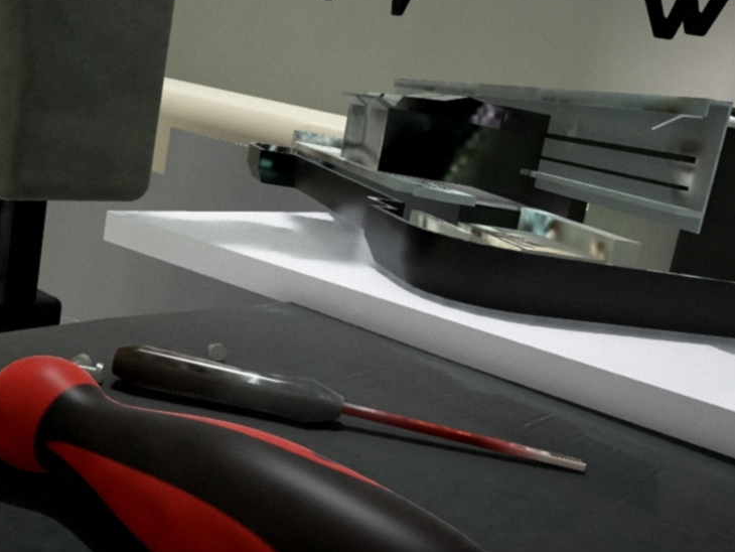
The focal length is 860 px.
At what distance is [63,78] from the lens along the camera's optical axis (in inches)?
28.95

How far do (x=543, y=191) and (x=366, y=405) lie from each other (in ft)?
0.98

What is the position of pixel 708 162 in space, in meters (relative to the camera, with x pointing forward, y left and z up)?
(0.393, -0.157, 0.052)

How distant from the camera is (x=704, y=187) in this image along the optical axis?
0.39 meters

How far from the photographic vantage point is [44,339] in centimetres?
26.9

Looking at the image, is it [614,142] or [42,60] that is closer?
[614,142]

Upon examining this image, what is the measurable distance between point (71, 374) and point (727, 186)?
0.37 meters

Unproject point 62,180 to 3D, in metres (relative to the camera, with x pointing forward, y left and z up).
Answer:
(0.762, 0.271, 0.085)

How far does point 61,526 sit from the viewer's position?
0.17 m

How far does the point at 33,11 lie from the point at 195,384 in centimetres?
56.5

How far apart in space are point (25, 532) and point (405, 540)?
7.7cm

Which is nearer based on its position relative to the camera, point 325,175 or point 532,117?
point 532,117

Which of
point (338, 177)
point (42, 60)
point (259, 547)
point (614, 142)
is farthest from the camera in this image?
point (42, 60)

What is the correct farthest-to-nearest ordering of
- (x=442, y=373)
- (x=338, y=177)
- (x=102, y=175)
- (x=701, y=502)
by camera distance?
(x=102, y=175)
(x=338, y=177)
(x=442, y=373)
(x=701, y=502)

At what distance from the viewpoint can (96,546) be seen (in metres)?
0.17

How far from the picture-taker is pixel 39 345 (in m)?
0.26

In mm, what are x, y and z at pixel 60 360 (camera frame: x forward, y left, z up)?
(189, 67, -19)

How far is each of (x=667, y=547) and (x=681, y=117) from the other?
0.855ft

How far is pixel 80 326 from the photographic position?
288mm

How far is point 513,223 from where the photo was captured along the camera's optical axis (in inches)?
19.11

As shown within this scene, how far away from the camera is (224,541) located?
0.14 meters

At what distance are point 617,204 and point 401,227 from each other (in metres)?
0.14

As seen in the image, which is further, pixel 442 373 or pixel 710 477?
pixel 442 373
